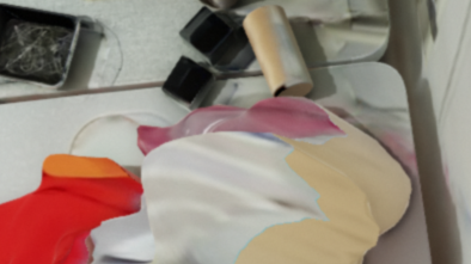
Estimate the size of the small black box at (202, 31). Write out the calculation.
Physical span ≈ 5.6 cm
Edge pixels: (190, 20), (226, 51)
Span in pixels = √((226 − 190)² + (51 − 20)²) = 48 px
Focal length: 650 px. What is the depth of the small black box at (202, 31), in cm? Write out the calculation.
Depth = focal length × physical span / span in pixels = 650 × 5.6 / 48 = 75.8 cm
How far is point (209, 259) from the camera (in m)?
0.560
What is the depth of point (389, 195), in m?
0.673
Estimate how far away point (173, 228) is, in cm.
57.1
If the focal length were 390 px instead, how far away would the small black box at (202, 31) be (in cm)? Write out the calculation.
Depth = focal length × physical span / span in pixels = 390 × 5.6 / 48 = 45.5 cm
